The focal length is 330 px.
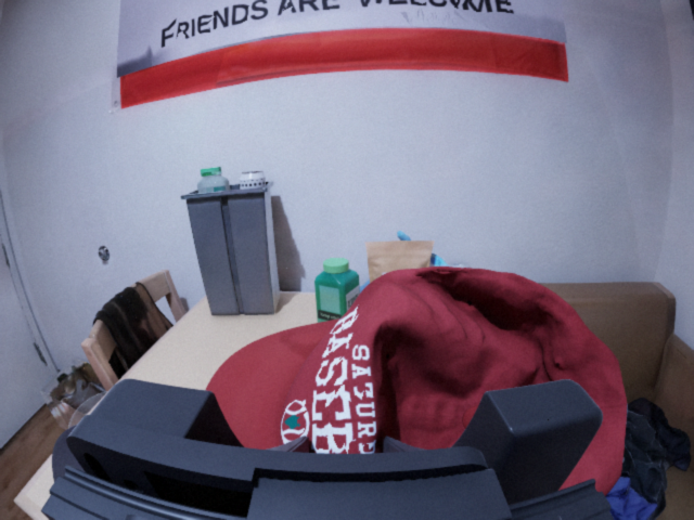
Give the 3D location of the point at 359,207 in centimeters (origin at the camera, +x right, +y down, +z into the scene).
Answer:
(3.6, -15.2, 93.6)

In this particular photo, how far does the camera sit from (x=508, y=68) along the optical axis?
0.738m

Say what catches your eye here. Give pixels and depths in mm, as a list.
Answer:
- grey bin [247, 212]: 780 mm

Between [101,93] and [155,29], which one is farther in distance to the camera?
[101,93]

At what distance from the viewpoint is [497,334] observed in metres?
0.168

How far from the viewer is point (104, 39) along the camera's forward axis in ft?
2.602

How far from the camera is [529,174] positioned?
843mm

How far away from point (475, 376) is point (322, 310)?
590 mm

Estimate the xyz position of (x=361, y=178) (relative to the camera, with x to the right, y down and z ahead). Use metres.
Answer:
(0.041, -0.232, 0.906)

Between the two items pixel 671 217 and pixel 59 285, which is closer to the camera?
pixel 671 217

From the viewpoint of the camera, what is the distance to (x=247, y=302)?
868 mm

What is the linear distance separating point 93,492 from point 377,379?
12.1cm

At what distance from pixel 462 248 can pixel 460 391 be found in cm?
84.3

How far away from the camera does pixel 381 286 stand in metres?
0.172

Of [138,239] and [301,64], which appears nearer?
[301,64]

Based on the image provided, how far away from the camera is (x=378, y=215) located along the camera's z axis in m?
0.937

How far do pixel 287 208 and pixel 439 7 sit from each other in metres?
0.747

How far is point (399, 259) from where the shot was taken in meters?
0.769
